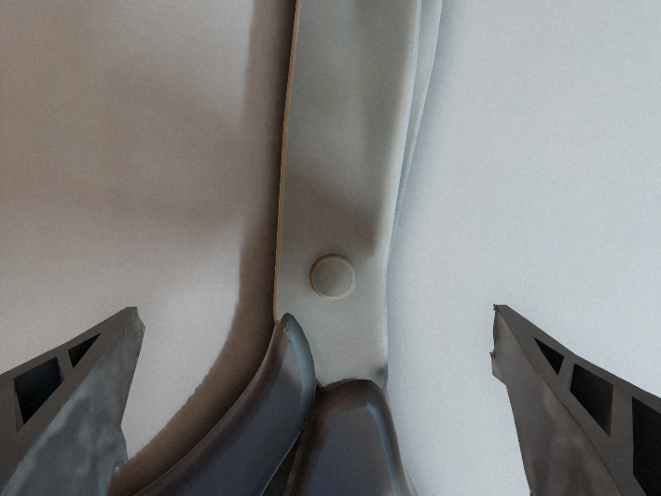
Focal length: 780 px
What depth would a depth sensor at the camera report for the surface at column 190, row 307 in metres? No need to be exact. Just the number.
0.14

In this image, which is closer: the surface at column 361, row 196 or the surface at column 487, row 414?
surface at column 361, row 196

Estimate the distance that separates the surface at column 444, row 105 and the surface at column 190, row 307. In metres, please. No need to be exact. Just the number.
0.06

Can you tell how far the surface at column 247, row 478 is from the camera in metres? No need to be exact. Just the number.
0.14

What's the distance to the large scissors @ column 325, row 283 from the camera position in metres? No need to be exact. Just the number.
0.13

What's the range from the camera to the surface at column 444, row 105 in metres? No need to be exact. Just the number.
0.13

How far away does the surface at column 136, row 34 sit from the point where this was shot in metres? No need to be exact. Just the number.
0.13

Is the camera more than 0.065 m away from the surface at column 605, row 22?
Yes.

